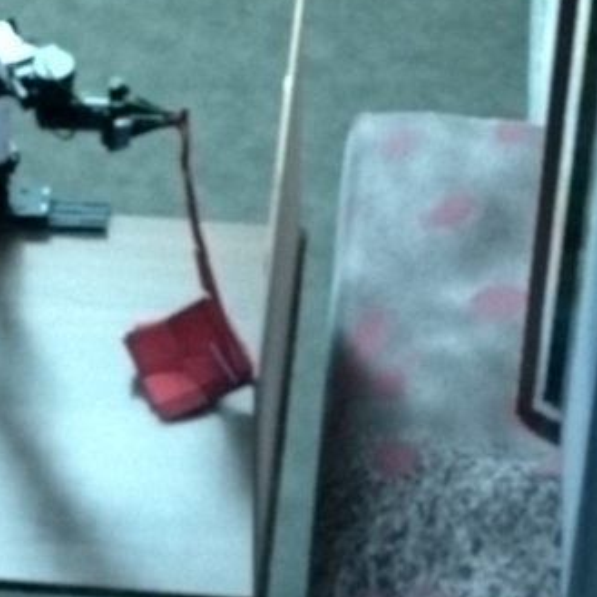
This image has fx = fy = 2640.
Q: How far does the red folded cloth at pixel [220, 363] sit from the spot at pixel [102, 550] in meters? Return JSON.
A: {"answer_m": 0.38}
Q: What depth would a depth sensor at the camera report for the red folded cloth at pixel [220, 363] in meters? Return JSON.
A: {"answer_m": 4.21}
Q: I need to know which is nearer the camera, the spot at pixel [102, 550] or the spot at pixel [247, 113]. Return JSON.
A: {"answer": "spot at pixel [102, 550]"}
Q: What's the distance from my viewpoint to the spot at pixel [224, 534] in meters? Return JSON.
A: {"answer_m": 4.06}
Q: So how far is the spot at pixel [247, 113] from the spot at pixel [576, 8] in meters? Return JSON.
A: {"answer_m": 2.17}
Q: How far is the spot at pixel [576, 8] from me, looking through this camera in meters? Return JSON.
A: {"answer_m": 3.72}
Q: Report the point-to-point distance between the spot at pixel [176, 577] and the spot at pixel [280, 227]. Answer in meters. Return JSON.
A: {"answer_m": 0.56}
